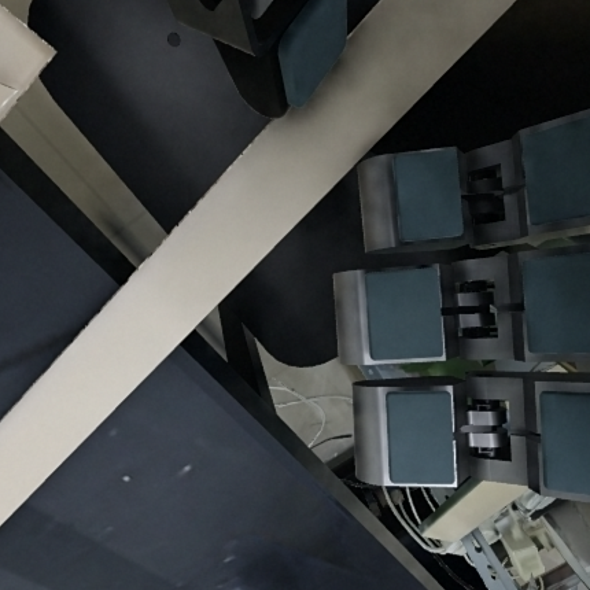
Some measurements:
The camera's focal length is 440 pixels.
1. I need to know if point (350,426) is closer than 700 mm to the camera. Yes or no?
no
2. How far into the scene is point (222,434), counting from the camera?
160 mm
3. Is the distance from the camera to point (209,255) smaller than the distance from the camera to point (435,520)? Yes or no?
yes
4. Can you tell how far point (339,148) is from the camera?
121 mm
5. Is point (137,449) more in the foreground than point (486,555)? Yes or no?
yes
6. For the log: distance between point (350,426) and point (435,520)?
739 mm
